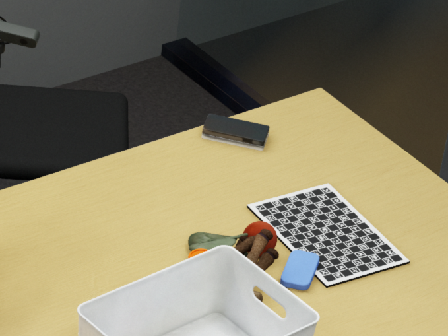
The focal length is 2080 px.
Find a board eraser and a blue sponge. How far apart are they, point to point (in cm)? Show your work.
Board eraser: at (253, 132), depth ≈ 467.2 cm
Blue sponge: at (296, 267), depth ≈ 429.0 cm
Difference across the image ≈ 31.1 cm
Depth difference = 467.2 − 429.0 = 38.2 cm
Distance = √(difference across the image² + depth difference²) = √(31.1² + 38.2²) = 49.3 cm
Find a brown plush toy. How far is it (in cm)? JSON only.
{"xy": [245, 245], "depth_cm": 424.5}
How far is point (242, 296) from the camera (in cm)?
408.4
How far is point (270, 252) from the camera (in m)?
4.250
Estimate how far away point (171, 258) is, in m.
4.288
